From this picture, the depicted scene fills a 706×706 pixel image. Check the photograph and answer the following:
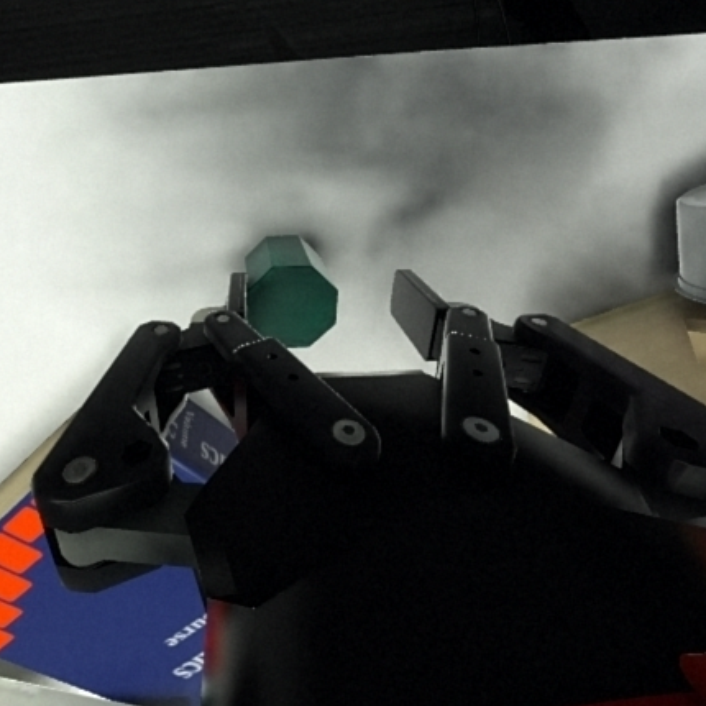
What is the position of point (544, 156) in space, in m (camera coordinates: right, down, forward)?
(0.083, -0.097, 0.188)

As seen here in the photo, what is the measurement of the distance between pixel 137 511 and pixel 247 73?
0.502ft

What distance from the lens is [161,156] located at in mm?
132

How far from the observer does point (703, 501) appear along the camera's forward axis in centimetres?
10.0

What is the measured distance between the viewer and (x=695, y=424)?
0.341 ft

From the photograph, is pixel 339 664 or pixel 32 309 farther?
pixel 32 309

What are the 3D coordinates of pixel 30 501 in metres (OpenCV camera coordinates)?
(-0.153, 0.067, 0.163)

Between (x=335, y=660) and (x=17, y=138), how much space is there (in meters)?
0.190

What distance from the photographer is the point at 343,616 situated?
4.6cm

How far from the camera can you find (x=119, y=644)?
0.239 meters

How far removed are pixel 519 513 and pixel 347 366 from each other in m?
0.182

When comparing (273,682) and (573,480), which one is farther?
(573,480)

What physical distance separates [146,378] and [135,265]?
0.102 meters

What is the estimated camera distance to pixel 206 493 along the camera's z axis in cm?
7.0

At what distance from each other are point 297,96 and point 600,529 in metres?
0.158

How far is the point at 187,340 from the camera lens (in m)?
0.109

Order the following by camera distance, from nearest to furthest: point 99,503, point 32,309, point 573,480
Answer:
point 99,503 → point 573,480 → point 32,309

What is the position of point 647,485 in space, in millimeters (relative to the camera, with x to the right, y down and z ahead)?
(52, 21, 101)

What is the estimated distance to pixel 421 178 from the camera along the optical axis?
176 mm

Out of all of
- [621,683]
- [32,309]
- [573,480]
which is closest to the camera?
[621,683]

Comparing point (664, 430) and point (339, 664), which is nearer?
point (339, 664)

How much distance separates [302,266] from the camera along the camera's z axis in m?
0.142

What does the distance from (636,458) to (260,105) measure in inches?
6.13
